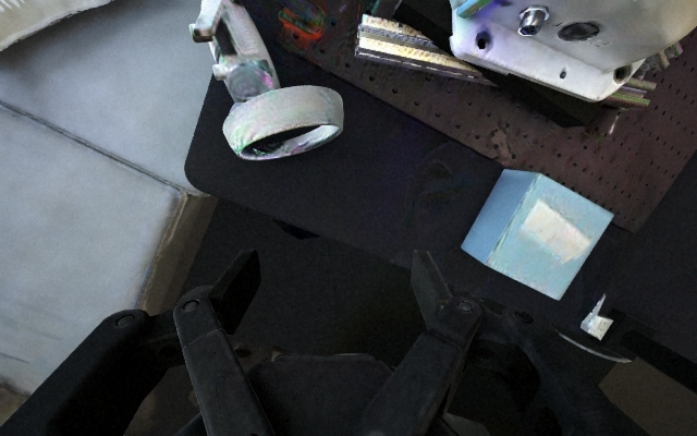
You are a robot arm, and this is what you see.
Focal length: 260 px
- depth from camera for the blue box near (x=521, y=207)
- approx. 25.8 centimetres
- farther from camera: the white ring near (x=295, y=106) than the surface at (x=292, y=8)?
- no
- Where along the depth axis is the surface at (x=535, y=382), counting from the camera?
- approx. 8.6 centimetres
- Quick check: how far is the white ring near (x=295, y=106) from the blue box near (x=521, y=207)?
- approx. 23.5 centimetres
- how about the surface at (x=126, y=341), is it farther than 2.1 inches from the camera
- yes
